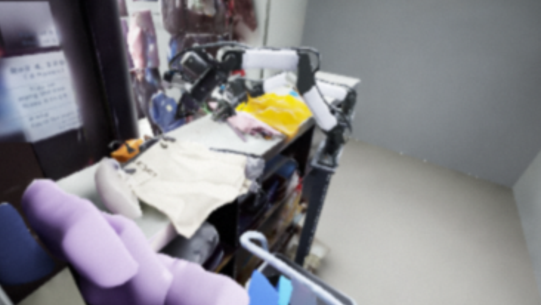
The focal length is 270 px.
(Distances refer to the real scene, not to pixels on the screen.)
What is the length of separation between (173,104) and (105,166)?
7.893 ft

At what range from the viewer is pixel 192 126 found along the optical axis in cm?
125.0

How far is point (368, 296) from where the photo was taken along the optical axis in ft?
6.141

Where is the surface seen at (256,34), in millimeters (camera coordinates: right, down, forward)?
(-171, -1225, 2789)

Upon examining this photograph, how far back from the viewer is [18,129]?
2.350 feet

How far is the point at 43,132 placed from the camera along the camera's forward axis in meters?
0.778

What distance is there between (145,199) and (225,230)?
2.008 feet

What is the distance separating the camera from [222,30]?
256.5cm

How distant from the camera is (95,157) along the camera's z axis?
964mm

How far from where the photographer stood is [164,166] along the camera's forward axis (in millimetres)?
883

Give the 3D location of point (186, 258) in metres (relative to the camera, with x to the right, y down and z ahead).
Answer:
(-0.343, 0.426, 1.029)

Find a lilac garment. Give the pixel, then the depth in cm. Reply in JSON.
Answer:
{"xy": [102, 245], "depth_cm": 41.3}

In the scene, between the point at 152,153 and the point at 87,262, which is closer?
the point at 87,262

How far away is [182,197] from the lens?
78.0 centimetres

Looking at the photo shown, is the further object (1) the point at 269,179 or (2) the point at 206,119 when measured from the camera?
(1) the point at 269,179

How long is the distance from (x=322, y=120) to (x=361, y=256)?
1567mm

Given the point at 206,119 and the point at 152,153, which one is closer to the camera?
the point at 152,153

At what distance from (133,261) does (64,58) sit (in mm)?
711
